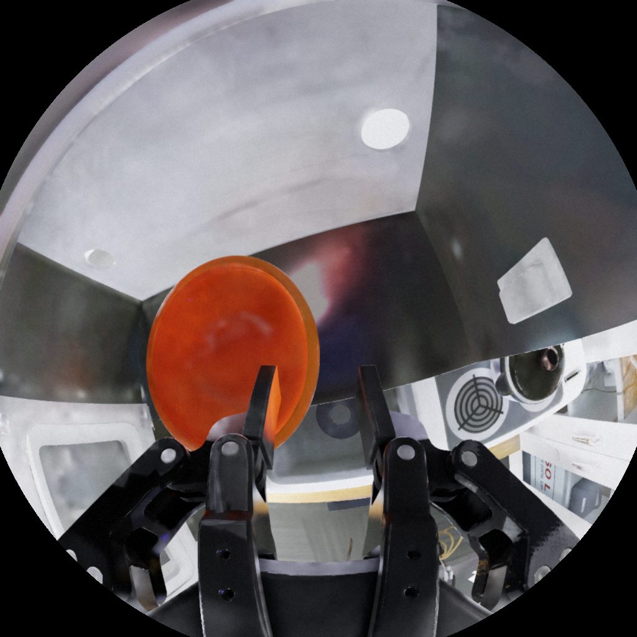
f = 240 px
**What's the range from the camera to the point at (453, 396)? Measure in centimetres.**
30.3cm

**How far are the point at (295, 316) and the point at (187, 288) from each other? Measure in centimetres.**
7.0cm

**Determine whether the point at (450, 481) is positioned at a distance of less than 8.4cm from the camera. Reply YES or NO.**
YES

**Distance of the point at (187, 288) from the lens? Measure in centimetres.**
12.9cm

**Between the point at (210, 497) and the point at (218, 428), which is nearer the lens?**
the point at (210, 497)

